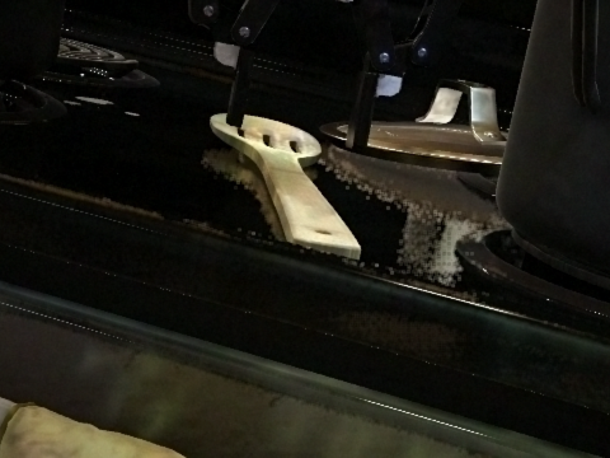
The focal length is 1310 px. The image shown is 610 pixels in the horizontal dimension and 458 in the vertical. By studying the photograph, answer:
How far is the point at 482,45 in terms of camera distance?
1.036 m

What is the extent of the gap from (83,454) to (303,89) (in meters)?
0.659

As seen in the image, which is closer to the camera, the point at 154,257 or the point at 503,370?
the point at 503,370

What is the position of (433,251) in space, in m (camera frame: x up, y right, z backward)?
(-0.010, 0.056, -0.569)

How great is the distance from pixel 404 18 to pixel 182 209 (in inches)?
21.50

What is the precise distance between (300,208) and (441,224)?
10.5 cm

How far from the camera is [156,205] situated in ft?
1.786

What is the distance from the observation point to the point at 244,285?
1.557ft

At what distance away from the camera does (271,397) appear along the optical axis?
1.541 feet

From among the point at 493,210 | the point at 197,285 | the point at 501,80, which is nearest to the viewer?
the point at 197,285

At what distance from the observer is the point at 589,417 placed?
45.0cm

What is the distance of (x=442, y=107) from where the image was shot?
857mm

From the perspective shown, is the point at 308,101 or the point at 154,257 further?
the point at 308,101

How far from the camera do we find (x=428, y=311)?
455mm

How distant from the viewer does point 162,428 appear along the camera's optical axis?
0.485 metres

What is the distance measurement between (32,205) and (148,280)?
0.054 metres

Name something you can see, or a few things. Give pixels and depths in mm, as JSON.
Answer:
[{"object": "slotted wooden spoon", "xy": [315, 227], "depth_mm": 522}]

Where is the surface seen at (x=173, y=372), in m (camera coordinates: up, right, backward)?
(-0.052, -0.048, -0.480)
